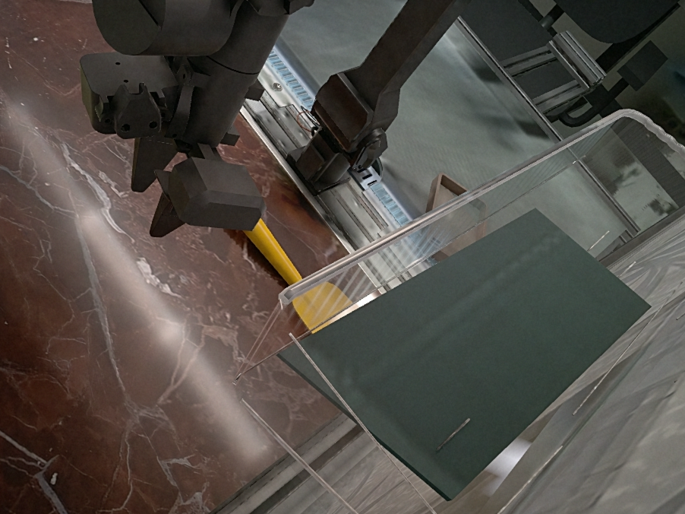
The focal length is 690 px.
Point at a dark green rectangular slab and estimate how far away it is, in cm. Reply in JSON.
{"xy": [514, 312], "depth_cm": 37.8}
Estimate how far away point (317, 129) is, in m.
0.847
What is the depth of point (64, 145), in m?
0.698
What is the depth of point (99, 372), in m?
0.598
